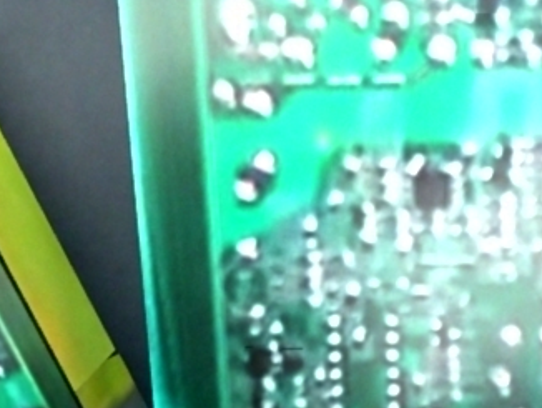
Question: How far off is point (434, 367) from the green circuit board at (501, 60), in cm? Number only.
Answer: 5.0

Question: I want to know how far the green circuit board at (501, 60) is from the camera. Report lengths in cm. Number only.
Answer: 9.0

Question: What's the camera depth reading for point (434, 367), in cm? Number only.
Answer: 10.4

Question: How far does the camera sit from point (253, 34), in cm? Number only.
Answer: 9.7

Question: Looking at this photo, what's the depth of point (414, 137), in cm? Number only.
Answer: 9.6

